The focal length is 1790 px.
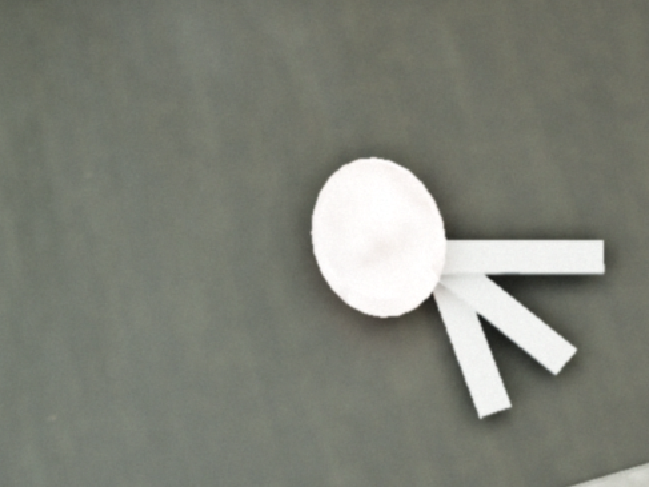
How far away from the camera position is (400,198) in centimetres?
63.4

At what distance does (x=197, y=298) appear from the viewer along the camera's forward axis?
2.183 ft

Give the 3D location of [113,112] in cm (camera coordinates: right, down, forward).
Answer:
(-8.0, -5.0, 68.4)

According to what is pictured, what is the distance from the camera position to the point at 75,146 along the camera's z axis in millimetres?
682

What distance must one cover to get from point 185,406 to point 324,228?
85mm

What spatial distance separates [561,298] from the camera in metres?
0.656

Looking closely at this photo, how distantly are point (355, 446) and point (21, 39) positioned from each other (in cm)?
20.4

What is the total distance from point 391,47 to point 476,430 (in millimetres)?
150

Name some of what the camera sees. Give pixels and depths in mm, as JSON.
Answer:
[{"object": "oval disc", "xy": [368, 255], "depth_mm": 629}]

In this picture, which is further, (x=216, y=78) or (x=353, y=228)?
(x=216, y=78)

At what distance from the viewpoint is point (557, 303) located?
0.656 m

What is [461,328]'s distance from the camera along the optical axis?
652mm

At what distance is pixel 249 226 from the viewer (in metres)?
0.670

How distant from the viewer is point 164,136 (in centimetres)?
68.0

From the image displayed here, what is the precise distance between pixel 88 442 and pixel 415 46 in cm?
19.3

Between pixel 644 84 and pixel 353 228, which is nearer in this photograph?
pixel 353 228

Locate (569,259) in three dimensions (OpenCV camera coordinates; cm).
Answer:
(8.9, 0.6, 65.0)
